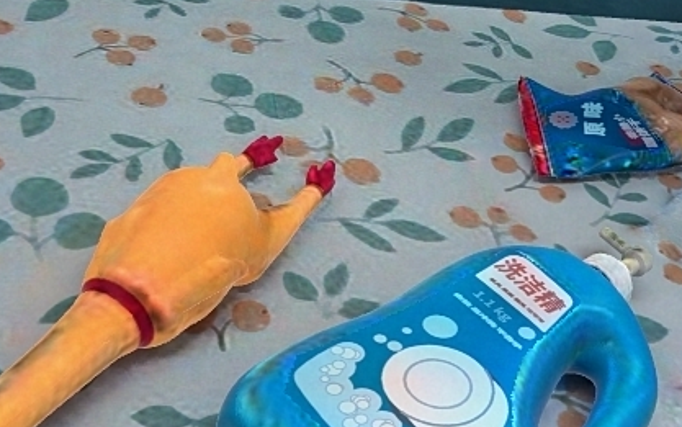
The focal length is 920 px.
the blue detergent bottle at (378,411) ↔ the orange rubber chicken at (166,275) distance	13.1cm
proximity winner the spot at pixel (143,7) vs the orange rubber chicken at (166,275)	the orange rubber chicken at (166,275)
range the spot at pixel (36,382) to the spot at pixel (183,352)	8.7cm
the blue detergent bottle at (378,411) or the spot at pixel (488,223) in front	the blue detergent bottle at (378,411)
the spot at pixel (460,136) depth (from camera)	69.3cm
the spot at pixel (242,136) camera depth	65.0cm
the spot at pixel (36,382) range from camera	42.5cm
